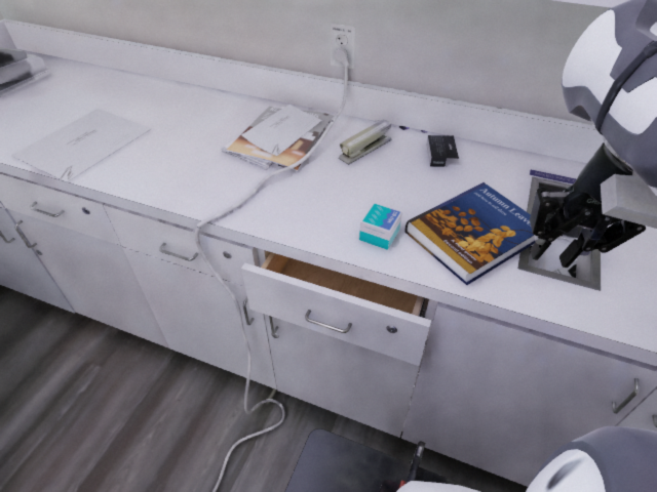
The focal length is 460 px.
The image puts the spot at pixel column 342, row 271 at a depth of one hundred three centimetres.
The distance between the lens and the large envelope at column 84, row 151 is one hundred thirty centimetres.
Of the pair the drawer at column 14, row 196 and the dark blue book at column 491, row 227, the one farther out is the drawer.
